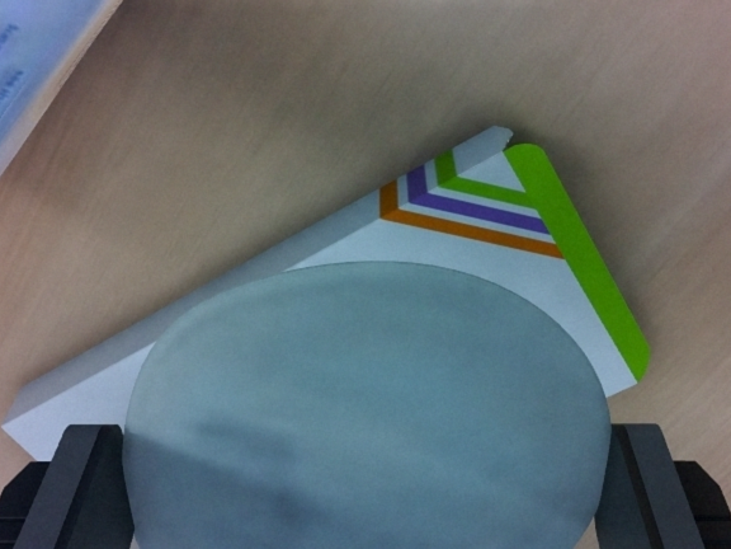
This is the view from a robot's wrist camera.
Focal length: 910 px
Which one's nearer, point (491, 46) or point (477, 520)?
Point (477, 520).
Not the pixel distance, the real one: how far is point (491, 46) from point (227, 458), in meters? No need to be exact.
Around 0.20 m.
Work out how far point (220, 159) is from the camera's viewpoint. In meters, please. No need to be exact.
Around 0.32 m.
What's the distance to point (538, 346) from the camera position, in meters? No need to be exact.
Around 0.12 m.
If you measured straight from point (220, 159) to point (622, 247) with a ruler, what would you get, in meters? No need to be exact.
Around 0.15 m.
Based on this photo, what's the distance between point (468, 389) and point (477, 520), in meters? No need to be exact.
Around 0.03 m.
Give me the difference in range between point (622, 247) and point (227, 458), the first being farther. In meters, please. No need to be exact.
Around 0.20 m.
